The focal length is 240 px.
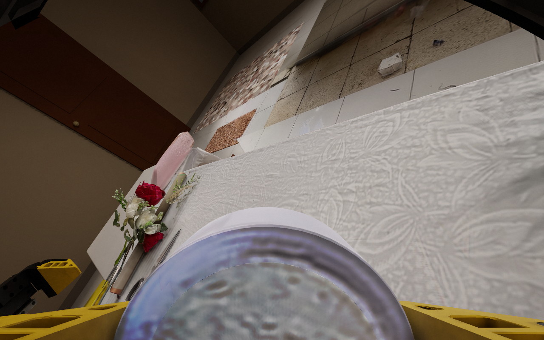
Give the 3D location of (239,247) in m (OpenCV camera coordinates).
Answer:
(-0.008, 0.020, 0.062)

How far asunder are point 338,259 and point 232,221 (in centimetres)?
3.2

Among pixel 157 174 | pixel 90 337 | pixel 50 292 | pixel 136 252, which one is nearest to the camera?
pixel 90 337

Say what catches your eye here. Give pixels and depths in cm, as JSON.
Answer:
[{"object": "pink roll", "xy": [177, 157], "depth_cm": 98.9}, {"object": "off-white block", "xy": [385, 68], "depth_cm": 98.9}, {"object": "beige roll", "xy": [117, 285], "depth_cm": 51.2}]

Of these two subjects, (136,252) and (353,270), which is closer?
(353,270)

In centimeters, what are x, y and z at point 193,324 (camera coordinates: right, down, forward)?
(-2.0, 4.0, 6.1)

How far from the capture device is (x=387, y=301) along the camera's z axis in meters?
0.062

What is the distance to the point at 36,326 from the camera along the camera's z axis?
5.8 centimetres

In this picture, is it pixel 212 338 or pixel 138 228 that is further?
pixel 138 228

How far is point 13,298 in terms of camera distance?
36.7cm

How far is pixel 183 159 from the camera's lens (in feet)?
3.305

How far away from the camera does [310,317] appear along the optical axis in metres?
0.062

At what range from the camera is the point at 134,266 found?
21.34 inches

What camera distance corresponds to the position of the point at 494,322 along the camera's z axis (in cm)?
5.8

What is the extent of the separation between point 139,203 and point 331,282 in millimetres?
535

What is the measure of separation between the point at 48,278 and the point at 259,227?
53.1 cm

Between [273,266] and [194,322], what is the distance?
0.025 metres

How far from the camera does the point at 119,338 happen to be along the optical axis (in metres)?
0.062
